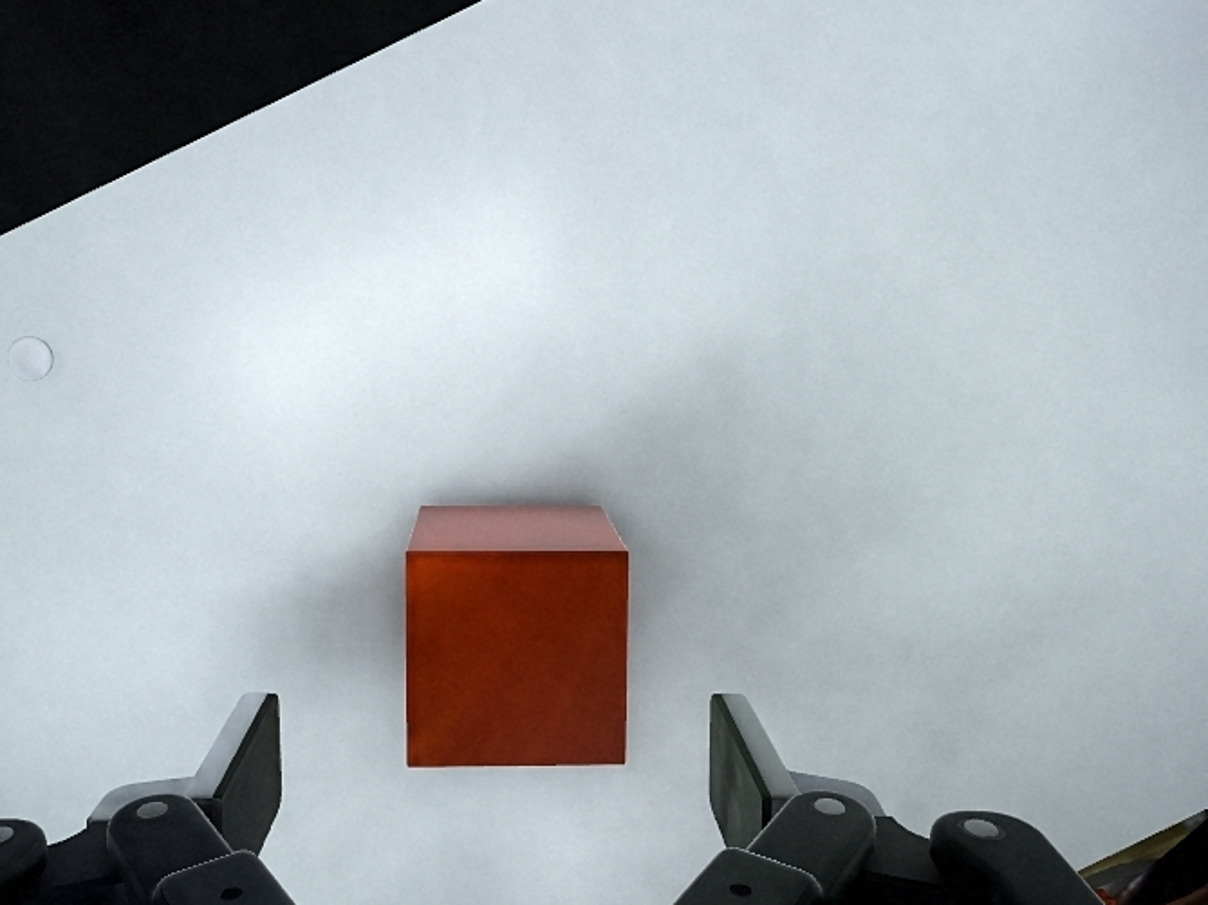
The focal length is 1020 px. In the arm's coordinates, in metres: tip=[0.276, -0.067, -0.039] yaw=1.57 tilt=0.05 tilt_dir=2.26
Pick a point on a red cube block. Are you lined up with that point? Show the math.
Red cube block: at (526, 672)
Where the gripper would land: (493, 656)
Gap right in the image: about 0.008 m
Gap up in the image: about -0.004 m
Image right, in the arm's axes = (cos(yaw), sin(yaw)) = (cos(1.57), sin(1.57)) = (0.001, 1.000)
Image up, in the arm's axes = (-sin(yaw), cos(yaw)) = (-1.000, 0.001)
Move = gap right * image right + gap up * image up = 0.008 * (0.001, 1.000) + (-0.004) * (-1.000, 0.001) = (0.004, 0.008) m
Target = tip + move = (0.276, -0.067) + (0.004, 0.008) = (0.280, -0.059) m
Length of the move = sqrt(0.004^2 + 0.008^2) = 0.009 m
Lined up (within 0.02 m)? 0.009 < 0.02, so yes
